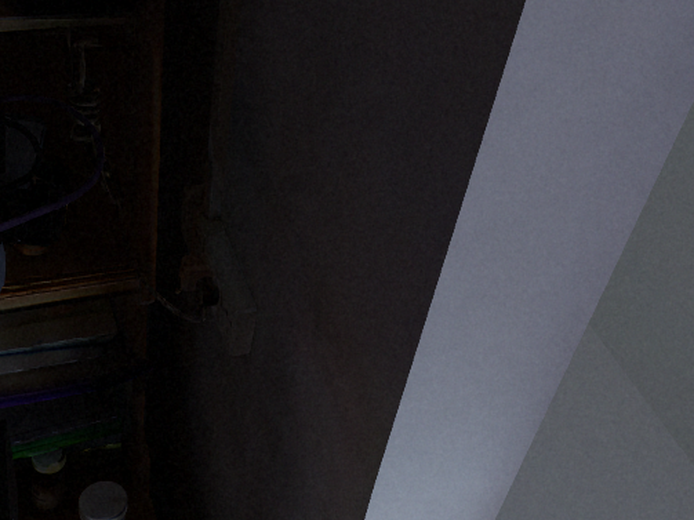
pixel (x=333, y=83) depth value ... 28.7 inches.
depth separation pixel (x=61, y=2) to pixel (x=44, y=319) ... 14.9 inches.
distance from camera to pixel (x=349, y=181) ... 28.6 inches.
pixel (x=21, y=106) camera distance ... 47.7 inches.
